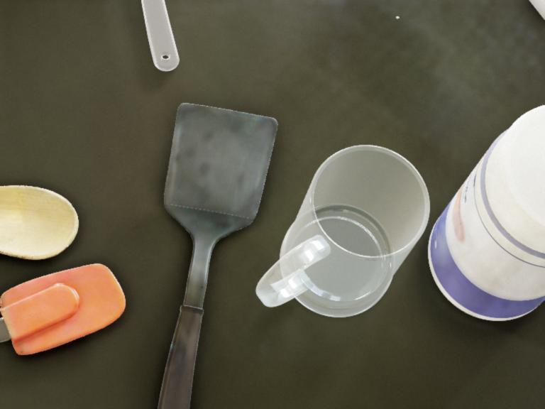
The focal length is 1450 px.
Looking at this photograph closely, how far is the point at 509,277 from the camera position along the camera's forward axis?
108.8 cm

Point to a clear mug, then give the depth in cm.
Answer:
(347,218), 119.1 cm

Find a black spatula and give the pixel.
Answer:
[231,145]

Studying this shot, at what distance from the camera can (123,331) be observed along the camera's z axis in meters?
1.15

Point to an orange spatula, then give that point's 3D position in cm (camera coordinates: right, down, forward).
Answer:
(42, 304), at (-18.1, 7.8, 114.0)

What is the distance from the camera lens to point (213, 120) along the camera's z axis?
3.899ft

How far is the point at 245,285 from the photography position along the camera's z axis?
1.18 meters

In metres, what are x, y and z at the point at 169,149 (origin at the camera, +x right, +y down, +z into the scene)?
(-0.085, -0.046, 1.210)

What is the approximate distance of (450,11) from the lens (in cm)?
128.7

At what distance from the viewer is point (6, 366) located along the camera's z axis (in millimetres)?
1133

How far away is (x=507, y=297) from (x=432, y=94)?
0.707 feet

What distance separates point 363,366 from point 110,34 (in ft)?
1.16

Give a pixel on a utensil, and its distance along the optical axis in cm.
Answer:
(162, 29), 123.9 cm

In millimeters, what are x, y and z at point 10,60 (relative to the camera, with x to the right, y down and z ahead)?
(-220, -121, 1219)

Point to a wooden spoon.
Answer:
(40, 233)

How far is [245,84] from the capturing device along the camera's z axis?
4.064 ft

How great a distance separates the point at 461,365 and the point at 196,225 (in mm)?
243

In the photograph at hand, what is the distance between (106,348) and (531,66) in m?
0.45

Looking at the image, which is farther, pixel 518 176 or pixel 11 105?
pixel 11 105

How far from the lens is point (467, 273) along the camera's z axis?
44.45 inches

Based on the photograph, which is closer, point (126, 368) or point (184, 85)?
point (126, 368)
